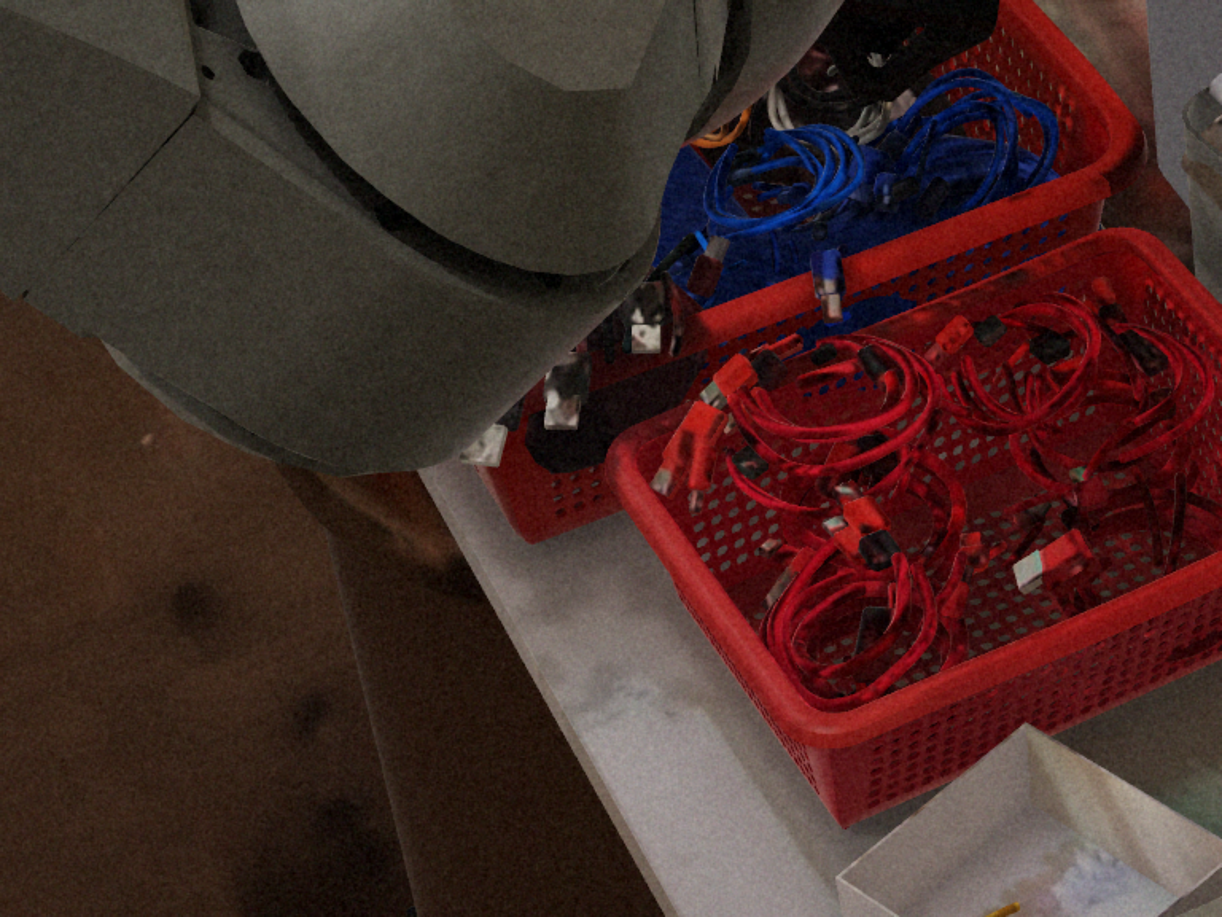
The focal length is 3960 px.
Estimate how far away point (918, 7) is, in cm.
123.2
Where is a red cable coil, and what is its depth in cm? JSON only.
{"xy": [874, 667], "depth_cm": 126.0}
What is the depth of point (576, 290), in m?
0.77
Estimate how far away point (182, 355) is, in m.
0.76
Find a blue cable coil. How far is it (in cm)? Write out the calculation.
Pixel: (815, 204)
Opposite edges: (703, 194), (865, 163)
Span in pixels = √((865 − 703)² + (194 − 163)²) = 165 px
Actual span ≈ 5.9 cm
Distance from the camera = focal length × actual span / span in pixels = 3960 × 5.9 / 165 = 141.6 cm
